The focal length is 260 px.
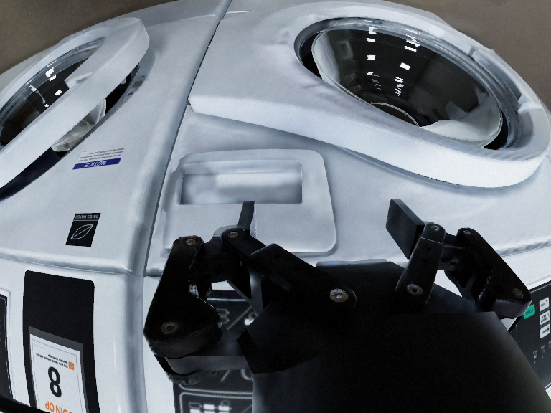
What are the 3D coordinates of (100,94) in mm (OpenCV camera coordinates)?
(-225, -144, 261)

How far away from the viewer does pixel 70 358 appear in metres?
0.149

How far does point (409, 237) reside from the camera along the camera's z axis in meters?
0.128

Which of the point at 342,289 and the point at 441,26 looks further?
the point at 441,26

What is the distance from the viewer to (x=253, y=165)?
0.227m

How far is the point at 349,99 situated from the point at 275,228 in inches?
5.69

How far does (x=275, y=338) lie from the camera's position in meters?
0.066

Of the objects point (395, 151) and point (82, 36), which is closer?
point (395, 151)

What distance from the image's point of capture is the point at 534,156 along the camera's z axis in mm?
198

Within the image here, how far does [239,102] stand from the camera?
237 millimetres

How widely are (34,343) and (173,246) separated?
0.227 metres

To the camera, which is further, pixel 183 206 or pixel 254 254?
pixel 183 206

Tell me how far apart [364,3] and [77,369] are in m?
0.726

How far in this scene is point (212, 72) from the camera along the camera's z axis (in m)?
0.269

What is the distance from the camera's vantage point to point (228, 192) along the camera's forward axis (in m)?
0.222

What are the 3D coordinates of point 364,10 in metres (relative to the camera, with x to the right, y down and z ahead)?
(0.184, -0.407, 0.414)

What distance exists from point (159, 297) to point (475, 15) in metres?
1.246
